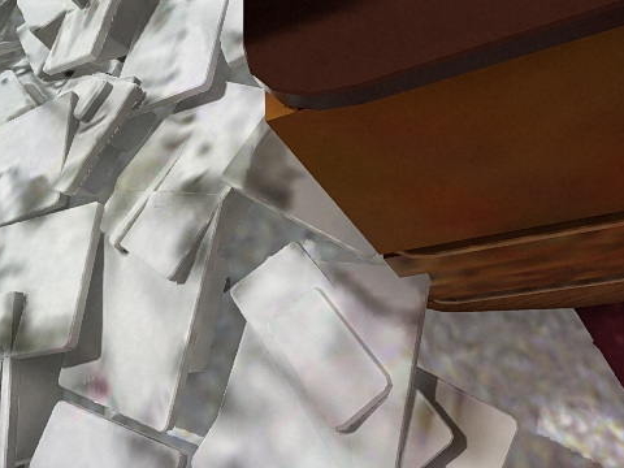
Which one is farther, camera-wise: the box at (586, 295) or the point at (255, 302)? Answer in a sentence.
The box at (586, 295) lies farther out.
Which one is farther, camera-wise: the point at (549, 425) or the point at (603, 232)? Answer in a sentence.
The point at (549, 425) lies farther out.
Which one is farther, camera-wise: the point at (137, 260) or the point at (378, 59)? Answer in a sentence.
The point at (137, 260) lies farther out.
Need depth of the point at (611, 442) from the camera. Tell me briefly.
Approximately 122 mm.
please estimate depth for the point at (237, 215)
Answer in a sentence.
It's roughly 117 mm from the lens.
